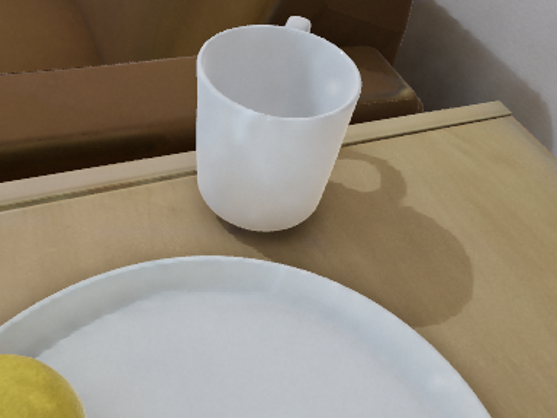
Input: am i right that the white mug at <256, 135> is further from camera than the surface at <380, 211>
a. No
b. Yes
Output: a
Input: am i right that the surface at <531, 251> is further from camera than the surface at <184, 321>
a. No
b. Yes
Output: b
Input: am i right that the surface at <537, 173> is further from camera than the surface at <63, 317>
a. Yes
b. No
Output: a
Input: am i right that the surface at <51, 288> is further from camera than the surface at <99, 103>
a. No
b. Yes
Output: a
